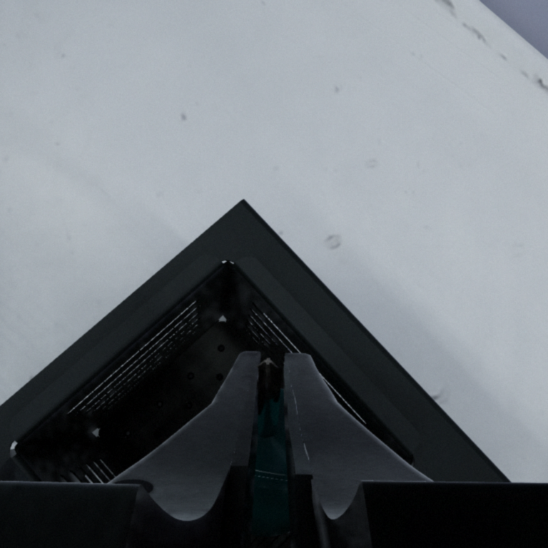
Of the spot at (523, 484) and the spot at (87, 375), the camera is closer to the spot at (523, 484).
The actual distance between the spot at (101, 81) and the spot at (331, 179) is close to 13 cm.
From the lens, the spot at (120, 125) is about 33 cm away.
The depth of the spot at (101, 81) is 33 cm.
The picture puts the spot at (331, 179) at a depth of 33 cm.
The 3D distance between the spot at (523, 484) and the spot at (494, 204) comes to 32 cm.
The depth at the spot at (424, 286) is 32 cm.
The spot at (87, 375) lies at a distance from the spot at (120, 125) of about 19 cm.
